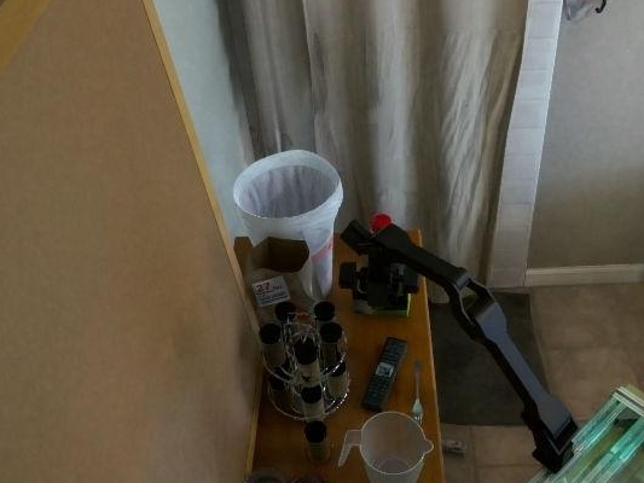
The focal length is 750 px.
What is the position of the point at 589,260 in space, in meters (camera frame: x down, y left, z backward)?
(0.074, -1.060, -2.941)

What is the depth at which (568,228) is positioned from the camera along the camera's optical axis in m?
2.830

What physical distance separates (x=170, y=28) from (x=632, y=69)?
1507mm

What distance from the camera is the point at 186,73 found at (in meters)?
1.741

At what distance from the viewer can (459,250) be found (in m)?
2.704

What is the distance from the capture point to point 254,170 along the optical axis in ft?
5.808

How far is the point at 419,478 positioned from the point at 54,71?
1060mm

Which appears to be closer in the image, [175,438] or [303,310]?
[175,438]

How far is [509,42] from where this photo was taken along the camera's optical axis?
83.12 inches

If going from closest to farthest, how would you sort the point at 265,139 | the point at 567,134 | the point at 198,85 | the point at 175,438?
the point at 175,438
the point at 198,85
the point at 265,139
the point at 567,134

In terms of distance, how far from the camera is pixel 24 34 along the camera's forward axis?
2.574 ft

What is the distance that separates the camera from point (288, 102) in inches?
89.30

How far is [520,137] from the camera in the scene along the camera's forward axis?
2.519 meters

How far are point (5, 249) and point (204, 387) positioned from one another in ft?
2.062

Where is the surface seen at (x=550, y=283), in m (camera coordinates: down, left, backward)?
(0.168, -0.927, -3.015)

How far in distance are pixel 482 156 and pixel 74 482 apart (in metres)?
1.866

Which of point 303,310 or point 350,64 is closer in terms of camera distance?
point 303,310
